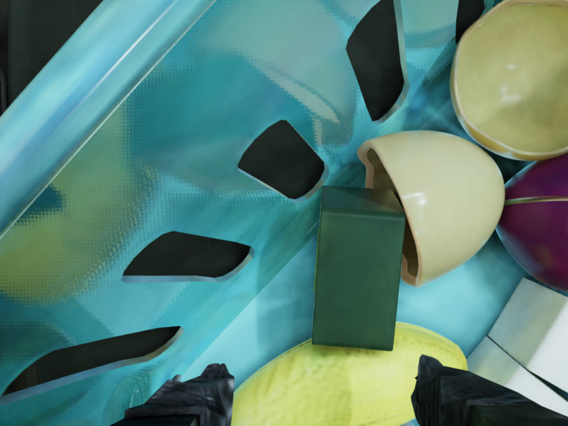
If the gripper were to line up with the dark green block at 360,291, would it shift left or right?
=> right
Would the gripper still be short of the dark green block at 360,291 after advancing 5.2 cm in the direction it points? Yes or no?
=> No.
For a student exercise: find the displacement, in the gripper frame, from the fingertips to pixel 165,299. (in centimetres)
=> left: 3.8, up: 0.3, forward: 2.7
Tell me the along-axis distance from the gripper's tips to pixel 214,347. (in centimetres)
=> 5.9
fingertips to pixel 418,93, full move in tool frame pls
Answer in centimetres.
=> right: 3.2, up: 4.4, forward: 7.8
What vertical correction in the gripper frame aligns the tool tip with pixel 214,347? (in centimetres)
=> down: 3.3
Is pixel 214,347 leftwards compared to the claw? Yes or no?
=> Yes.
